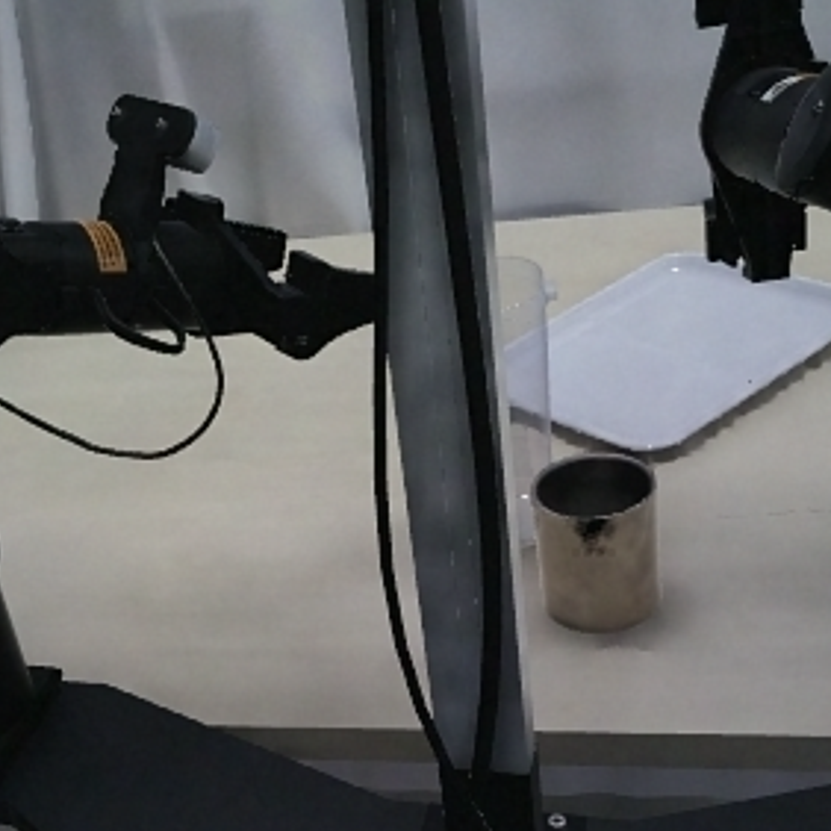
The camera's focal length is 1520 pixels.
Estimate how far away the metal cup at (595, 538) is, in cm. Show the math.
Real span ≈ 10.5 cm
Opposite edges: (591, 454), (601, 633)
Span in pixels = sqrt((601 - 591)^2 + (633 - 454)^2) = 179 px
Distance = focal length * real span / span in pixels = 1520 * 10.5 / 179 = 89.2 cm
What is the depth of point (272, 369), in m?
1.23
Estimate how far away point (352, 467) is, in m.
1.08
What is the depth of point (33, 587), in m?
1.03
